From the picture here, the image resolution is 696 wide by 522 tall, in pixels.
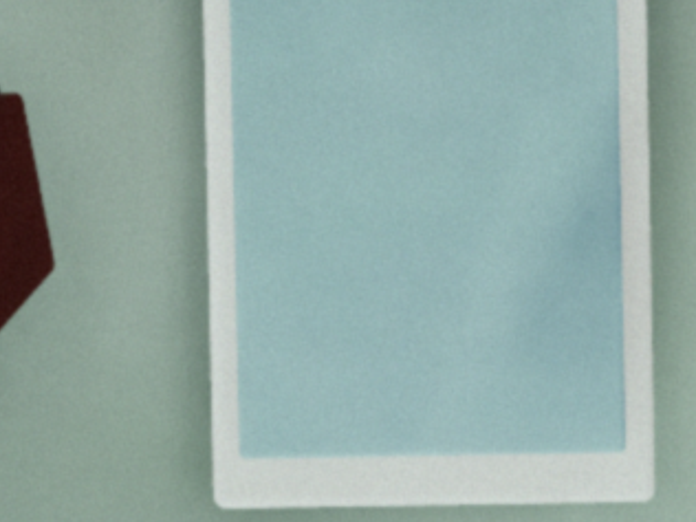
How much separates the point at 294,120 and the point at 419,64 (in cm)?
2.0

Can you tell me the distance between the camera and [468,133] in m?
0.119

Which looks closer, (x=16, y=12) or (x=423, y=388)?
(x=423, y=388)

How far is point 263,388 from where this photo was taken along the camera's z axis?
0.411 feet

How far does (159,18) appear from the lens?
14.9 centimetres

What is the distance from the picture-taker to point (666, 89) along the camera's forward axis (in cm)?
14.3

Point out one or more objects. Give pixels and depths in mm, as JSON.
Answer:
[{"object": "light blue flat rectangle", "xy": [373, 93], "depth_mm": 120}]

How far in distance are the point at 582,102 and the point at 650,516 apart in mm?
78

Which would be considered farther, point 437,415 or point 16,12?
point 16,12

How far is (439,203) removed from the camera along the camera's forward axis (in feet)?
0.395

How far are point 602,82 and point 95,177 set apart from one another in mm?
89

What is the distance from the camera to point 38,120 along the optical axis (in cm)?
15.3

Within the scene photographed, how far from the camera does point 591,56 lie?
116mm

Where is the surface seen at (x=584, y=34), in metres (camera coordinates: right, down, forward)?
(0.034, -0.032, 0.116)

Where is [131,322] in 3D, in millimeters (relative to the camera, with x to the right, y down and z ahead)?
(-38, 10, 155)

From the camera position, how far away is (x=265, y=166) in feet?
0.400

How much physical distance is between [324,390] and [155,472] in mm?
49
